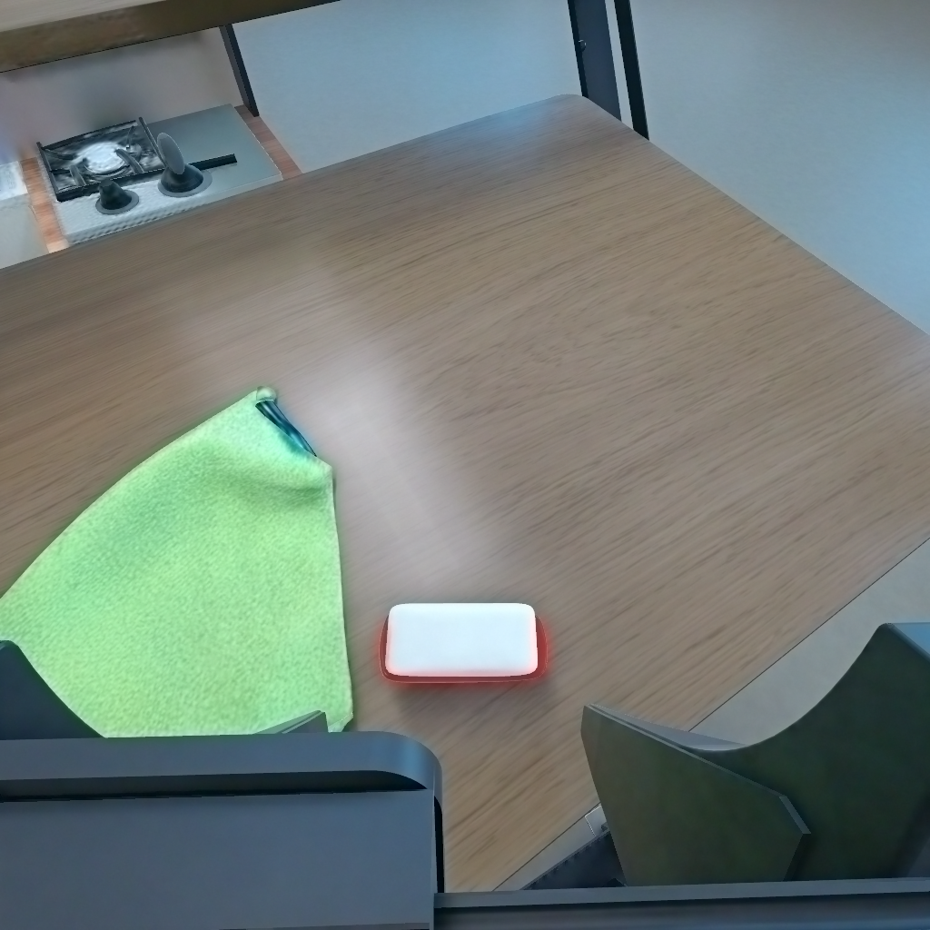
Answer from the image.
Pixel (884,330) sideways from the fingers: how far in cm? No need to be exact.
26 cm right
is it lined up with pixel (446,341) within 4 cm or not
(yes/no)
no
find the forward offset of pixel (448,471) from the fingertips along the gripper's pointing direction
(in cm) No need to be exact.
13 cm
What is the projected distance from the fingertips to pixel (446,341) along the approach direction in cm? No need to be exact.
20 cm
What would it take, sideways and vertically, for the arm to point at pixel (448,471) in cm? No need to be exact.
0 cm left / 2 cm up
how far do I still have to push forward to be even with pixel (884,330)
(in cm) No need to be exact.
21 cm
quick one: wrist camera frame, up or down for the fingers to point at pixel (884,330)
up
